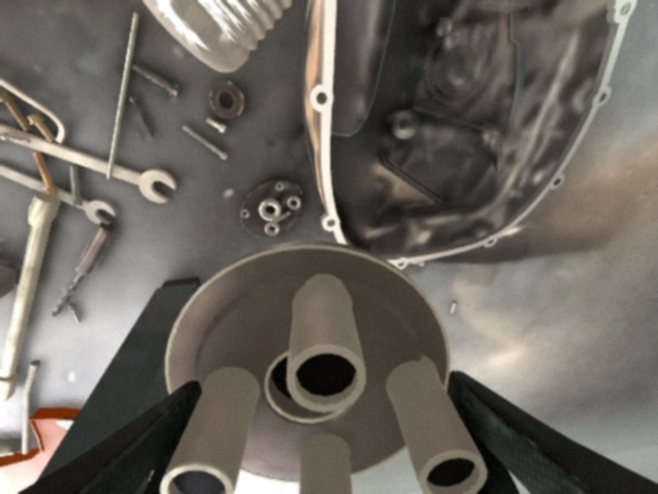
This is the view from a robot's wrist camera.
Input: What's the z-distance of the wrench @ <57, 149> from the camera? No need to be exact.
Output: Roughly 0.26 m.
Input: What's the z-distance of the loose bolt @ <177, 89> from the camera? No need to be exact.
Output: Roughly 0.25 m.
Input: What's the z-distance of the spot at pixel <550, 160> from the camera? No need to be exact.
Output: Roughly 0.26 m.
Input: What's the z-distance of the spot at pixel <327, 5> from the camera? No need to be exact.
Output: Roughly 0.15 m.
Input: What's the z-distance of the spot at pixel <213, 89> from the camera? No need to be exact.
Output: Roughly 0.25 m.
